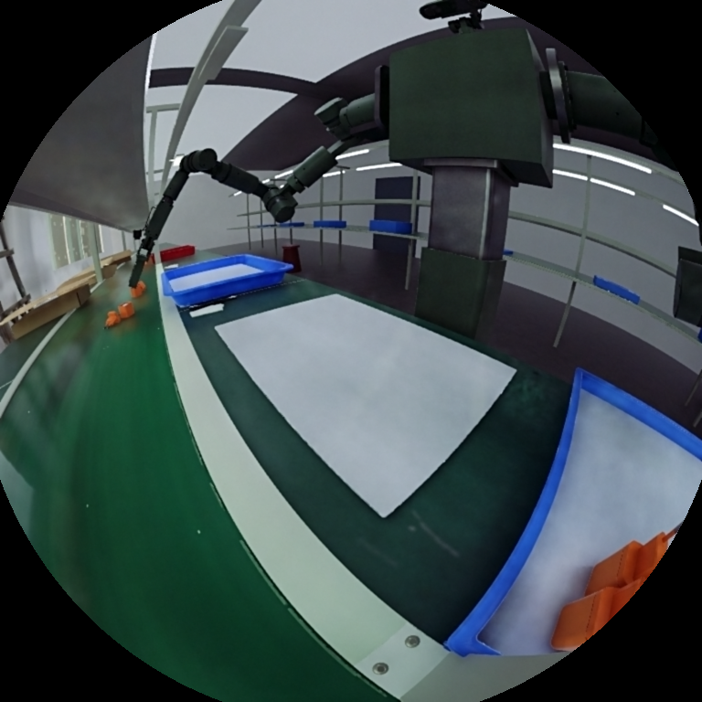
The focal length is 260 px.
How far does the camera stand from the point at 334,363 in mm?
312

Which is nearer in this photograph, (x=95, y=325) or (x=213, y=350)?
(x=213, y=350)

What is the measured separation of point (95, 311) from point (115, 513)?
0.853 metres

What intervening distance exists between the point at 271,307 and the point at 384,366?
0.957 feet

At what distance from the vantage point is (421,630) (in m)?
0.077

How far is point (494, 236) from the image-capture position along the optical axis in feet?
1.245

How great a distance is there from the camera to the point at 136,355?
0.329 metres

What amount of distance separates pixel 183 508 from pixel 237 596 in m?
0.080

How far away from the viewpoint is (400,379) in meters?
0.285

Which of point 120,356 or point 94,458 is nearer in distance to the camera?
point 94,458

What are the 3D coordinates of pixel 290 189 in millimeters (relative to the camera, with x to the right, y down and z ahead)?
(-186, -495, 668)

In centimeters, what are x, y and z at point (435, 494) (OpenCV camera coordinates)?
(6.2, 10.6, 16.3)

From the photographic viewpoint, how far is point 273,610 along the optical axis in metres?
0.090

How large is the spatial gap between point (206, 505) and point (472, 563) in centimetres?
18.9

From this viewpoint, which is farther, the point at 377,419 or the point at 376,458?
the point at 377,419

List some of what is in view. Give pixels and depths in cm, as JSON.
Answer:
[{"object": "flat cardboard box", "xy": [79, 294], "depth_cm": 61.3}, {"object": "white sheet", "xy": [303, 356], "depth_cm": 32.6}, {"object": "blue tray", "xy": [490, 604], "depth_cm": 6.8}]

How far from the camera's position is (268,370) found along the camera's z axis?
295mm

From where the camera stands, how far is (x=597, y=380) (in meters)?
0.231
